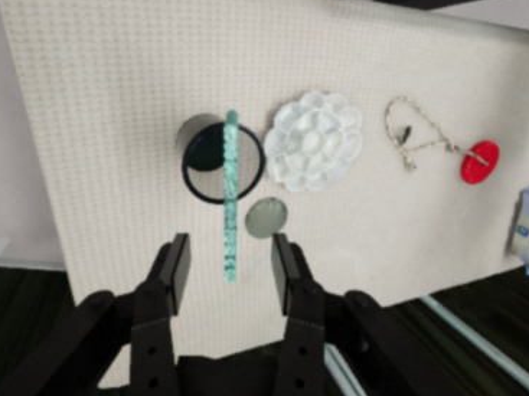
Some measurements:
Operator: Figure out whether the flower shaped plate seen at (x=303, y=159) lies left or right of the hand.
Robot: right
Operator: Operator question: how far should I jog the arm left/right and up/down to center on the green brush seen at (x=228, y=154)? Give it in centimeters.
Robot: left: 0 / up: 5
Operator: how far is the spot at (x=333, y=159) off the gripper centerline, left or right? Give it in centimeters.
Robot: right: 16
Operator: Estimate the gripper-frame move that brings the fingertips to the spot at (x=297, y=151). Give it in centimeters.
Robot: right: 10 / down: 2 / forward: 26
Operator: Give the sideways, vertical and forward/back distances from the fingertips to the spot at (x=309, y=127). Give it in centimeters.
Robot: right: 11 / up: 2 / forward: 27
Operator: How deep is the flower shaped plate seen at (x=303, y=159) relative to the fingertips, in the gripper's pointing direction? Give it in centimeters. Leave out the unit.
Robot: 28
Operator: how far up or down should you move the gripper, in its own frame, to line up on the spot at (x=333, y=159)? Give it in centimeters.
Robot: down: 4
